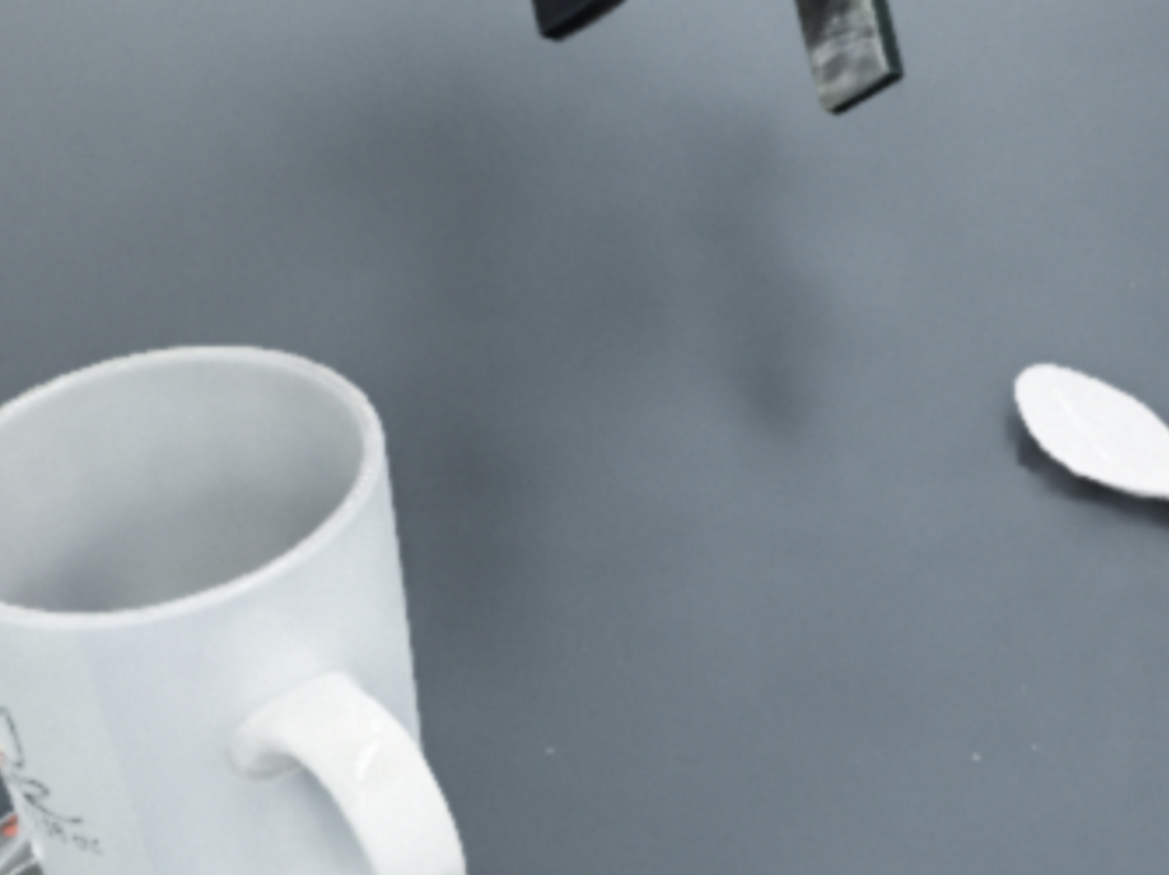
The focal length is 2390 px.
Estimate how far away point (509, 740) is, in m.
0.55
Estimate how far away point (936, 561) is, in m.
0.58
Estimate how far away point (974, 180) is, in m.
0.74
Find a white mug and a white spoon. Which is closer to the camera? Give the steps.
White mug: at (218, 547), depth ~ 47.9 cm
White spoon: at (1086, 446), depth ~ 61.2 cm
Comparison: 47.9 < 61.2
Closer to the camera: white mug
